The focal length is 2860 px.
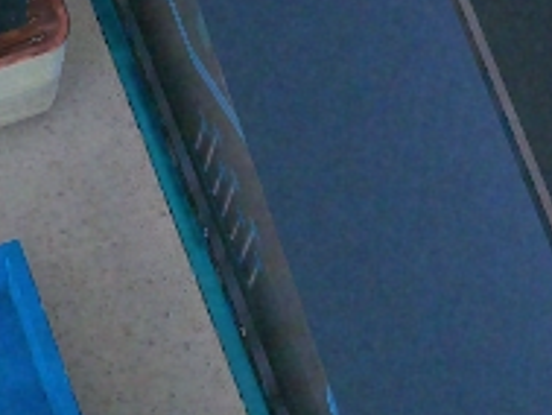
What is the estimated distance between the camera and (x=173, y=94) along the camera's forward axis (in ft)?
7.09

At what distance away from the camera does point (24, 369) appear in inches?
82.71

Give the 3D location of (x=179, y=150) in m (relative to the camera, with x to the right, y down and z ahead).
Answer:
(-0.074, -0.044, 2.198)

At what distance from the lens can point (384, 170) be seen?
3.918 feet

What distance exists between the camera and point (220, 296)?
212.9 cm

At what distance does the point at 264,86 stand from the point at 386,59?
0.05 m

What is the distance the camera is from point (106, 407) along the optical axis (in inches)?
82.77

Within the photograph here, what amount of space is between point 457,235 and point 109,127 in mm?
979

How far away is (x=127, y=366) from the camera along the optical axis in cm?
211.0

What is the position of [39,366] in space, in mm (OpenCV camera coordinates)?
(-170, 115, 2068)

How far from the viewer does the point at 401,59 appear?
120.5 centimetres

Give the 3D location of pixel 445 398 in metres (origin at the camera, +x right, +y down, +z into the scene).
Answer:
(0.070, 0.079, 1.176)

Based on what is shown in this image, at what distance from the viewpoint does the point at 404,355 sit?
3.867 feet

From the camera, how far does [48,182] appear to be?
2134 mm
